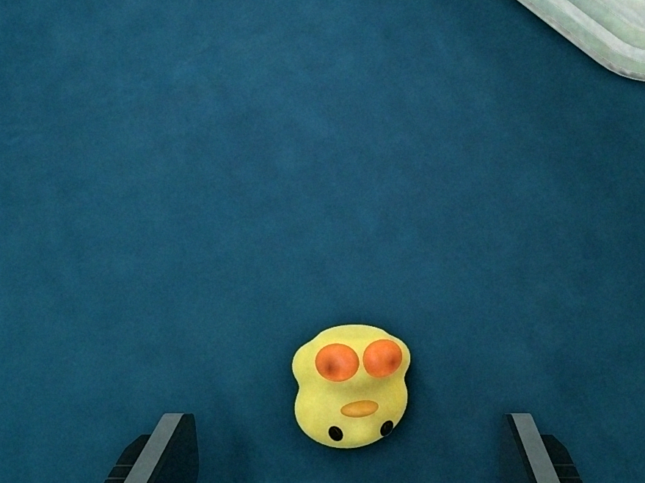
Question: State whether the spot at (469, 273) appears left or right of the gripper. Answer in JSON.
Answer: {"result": "right"}

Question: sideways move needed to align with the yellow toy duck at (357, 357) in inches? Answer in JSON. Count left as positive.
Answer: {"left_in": -0.1}

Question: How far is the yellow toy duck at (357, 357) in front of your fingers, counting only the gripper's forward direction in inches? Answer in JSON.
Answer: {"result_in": 0.3}

